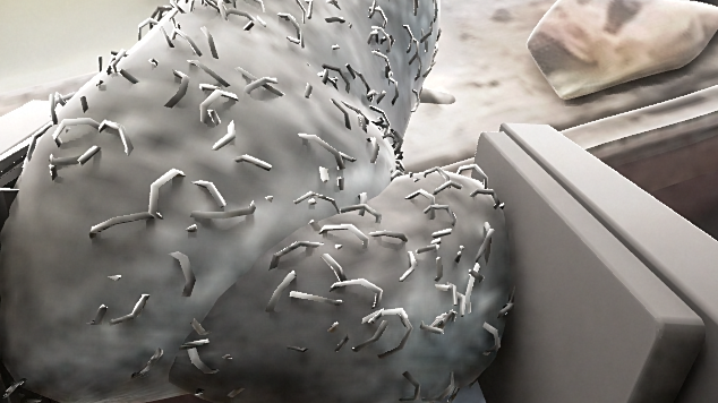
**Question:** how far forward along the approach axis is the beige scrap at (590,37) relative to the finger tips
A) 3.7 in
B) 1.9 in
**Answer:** A

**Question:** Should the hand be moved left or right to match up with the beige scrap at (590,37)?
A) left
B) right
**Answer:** B

